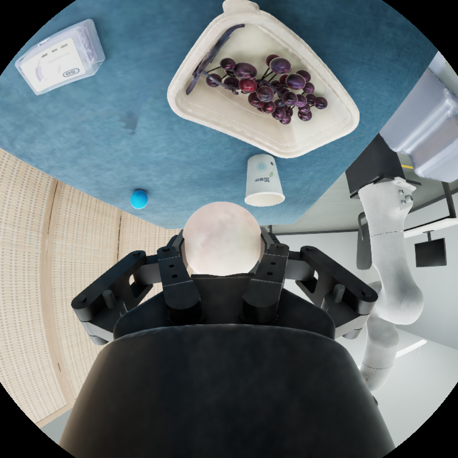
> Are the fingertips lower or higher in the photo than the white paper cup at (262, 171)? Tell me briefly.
The fingertips are lower in the photo.
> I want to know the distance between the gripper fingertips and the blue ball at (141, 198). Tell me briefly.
My estimate: 376 millimetres.
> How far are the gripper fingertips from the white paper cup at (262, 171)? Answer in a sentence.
The gap is 201 millimetres.
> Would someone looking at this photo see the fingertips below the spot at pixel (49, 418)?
No.
